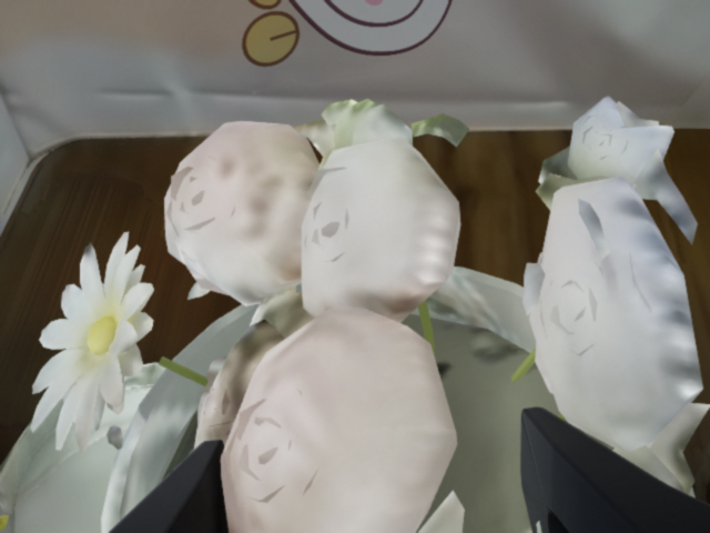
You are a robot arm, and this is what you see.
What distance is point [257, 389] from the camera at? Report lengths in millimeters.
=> 104mm
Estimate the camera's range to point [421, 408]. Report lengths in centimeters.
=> 9.3cm
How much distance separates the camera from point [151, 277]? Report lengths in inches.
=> 20.6in
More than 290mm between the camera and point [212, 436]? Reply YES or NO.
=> NO
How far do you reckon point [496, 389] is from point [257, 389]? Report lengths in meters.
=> 0.050m
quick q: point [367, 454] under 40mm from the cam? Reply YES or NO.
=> NO
